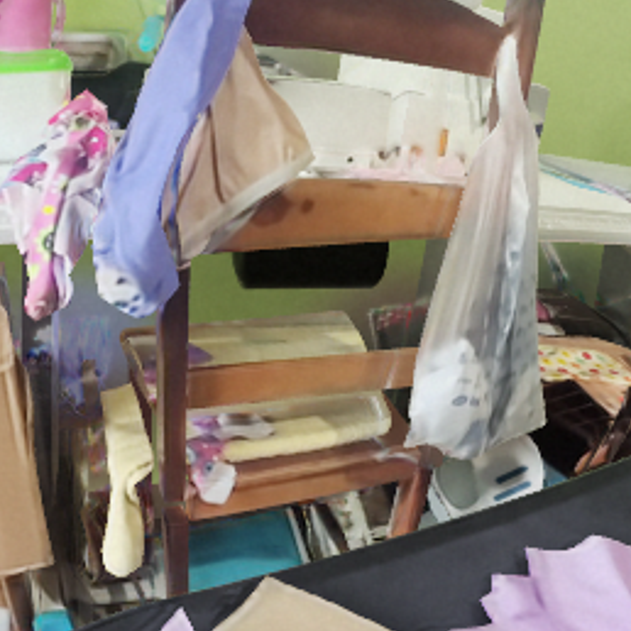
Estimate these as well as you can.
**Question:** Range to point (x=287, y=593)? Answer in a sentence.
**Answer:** In this image, the depth of point (x=287, y=593) is roughly 23 cm.

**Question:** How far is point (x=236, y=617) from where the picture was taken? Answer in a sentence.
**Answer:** The image puts point (x=236, y=617) at a depth of 23 cm.

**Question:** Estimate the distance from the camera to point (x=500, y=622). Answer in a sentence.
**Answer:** The camera is separated from point (x=500, y=622) by 24 cm.

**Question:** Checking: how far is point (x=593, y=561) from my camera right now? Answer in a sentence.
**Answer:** From the lens, point (x=593, y=561) is about 27 cm away.

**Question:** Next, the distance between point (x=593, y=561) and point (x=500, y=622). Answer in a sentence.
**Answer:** The segment joining point (x=593, y=561) and point (x=500, y=622) has a length of 6 cm.

